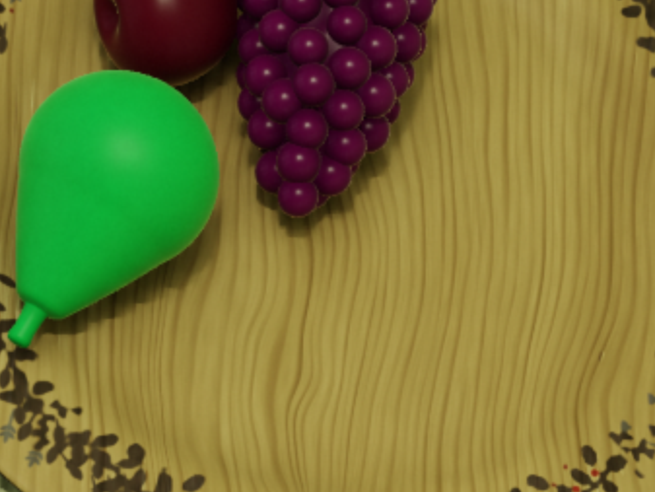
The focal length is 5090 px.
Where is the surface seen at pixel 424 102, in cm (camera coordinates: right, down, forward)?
(3.3, -4.9, 174.0)

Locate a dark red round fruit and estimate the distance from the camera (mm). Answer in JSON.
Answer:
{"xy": [156, 10], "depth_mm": 1692}

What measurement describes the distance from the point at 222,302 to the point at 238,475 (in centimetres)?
6.8

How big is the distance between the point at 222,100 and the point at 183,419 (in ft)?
0.409

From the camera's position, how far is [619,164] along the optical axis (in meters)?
1.737

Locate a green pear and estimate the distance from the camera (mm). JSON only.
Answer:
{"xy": [117, 191], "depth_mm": 1639}

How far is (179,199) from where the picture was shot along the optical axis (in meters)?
1.646

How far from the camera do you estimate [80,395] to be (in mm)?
1659

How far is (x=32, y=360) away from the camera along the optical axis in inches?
65.42

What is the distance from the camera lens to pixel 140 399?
166.9 centimetres

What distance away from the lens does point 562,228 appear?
5.647 feet

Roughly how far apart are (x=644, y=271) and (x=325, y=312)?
11.0 centimetres

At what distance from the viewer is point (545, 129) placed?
1740mm

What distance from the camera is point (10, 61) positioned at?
172.1cm

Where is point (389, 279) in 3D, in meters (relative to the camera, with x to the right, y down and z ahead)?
(0.021, 0.011, 1.703)

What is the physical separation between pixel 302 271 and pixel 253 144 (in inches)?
1.78

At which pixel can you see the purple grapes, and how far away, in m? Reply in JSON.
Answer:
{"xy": [348, 51], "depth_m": 1.687}
